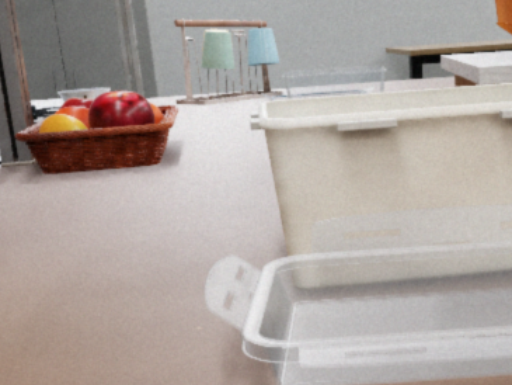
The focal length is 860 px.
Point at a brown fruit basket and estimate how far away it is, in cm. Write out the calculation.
Pixel: (68, 145)
Edge pixels: (31, 149), (168, 134)
Span in pixels = √((168 − 31)² + (149 − 134)²) = 138 px
Physical span ≈ 16.5 cm
Depth = focal length × physical span ÷ span in pixels = 860 × 16.5 ÷ 138 = 102.8 cm
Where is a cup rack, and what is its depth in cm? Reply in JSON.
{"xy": [197, 23], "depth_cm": 198.6}
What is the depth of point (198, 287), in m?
0.561
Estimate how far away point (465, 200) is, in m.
0.529
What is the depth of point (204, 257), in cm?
63.4
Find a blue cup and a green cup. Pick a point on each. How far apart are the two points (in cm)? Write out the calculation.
Blue cup: at (264, 41), depth ≈ 202.3 cm
Green cup: at (216, 54), depth ≈ 194.2 cm
Gap across the image ≈ 11.1 cm
Depth gap = 202.3 − 194.2 = 8.1 cm
Straight-line distance = √(gap across the image² + depth gap²) = √(11.1² + 8.1²) = 13.7 cm
